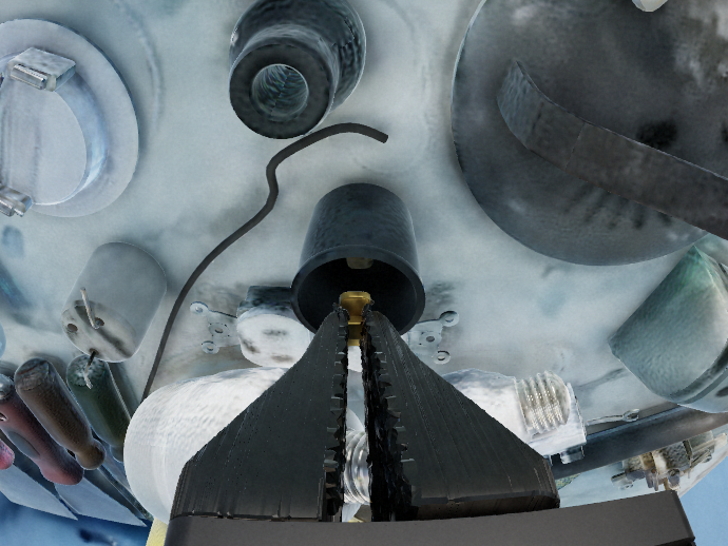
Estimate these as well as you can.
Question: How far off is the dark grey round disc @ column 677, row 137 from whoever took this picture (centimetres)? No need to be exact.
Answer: 14 centimeters

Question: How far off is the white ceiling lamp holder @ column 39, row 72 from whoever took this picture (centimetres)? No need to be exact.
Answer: 12 centimeters

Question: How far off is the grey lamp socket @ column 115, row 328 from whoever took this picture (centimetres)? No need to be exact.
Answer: 17 centimeters

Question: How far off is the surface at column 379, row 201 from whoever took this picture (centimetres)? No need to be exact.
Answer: 16 centimeters

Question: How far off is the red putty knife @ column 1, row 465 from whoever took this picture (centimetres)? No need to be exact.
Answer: 31 centimeters

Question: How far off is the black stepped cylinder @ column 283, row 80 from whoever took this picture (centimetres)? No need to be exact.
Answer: 13 centimeters

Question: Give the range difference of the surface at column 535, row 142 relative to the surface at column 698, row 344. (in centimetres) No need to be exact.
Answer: -5 centimeters

